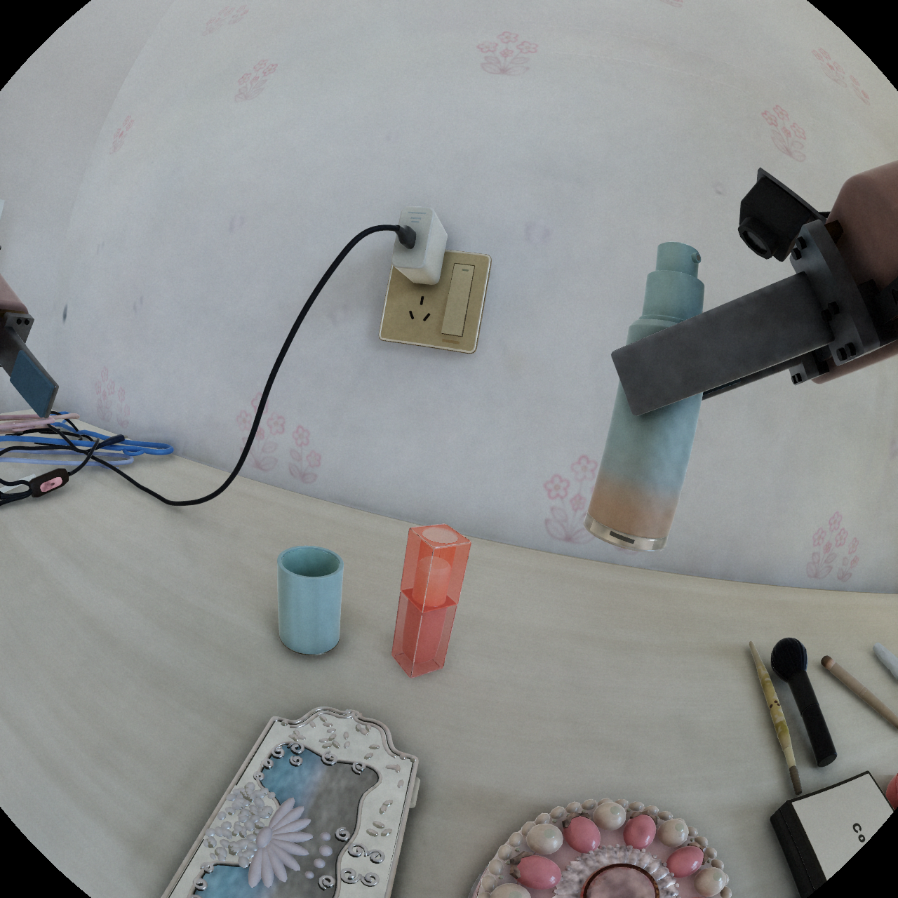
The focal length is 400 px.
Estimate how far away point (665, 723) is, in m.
0.146
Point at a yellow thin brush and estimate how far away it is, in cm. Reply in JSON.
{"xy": [774, 701], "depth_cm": 14.1}
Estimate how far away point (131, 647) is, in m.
0.132
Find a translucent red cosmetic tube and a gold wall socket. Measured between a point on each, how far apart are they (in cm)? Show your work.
Translucent red cosmetic tube: at (432, 565), depth ≈ 15.7 cm
Gold wall socket: at (447, 301), depth ≈ 31.5 cm
Gap across the image ≈ 17.1 cm
Depth gap = 31.5 - 15.7 = 15.8 cm
Straight-line distance = √(gap across the image² + depth gap²) = √(17.1² + 15.8²) = 23.3 cm
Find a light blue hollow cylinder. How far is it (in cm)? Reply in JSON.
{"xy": [316, 574], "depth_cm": 19.1}
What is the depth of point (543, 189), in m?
0.296
